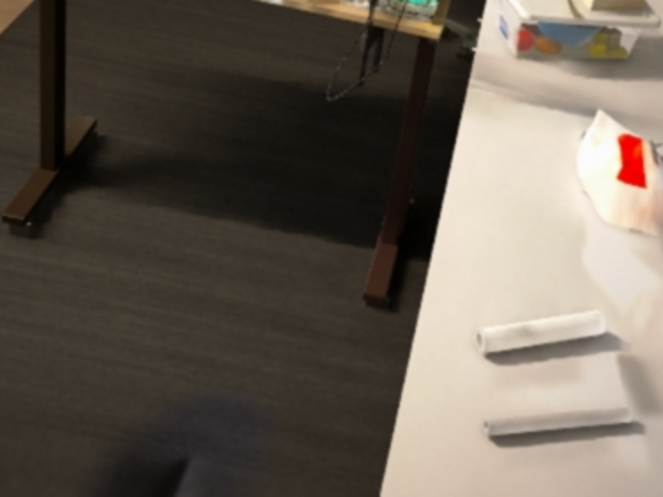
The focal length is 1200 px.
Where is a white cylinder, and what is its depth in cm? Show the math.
Pixel: (492, 336)
Endpoints: (475, 342), (604, 321)
Size in the image = √((604 - 475)² + (342 - 321)²) = 131 px
Physical size ≈ 21.3 cm
Depth = focal length · physical size / size in the image = 1200 · 21.3 / 131 = 195.1 cm
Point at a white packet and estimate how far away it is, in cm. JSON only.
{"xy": [624, 177], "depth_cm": 221.1}
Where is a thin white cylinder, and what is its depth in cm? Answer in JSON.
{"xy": [579, 420], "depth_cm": 172.5}
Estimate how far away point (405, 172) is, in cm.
356.6
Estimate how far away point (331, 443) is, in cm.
306.9
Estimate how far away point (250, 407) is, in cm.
312.6
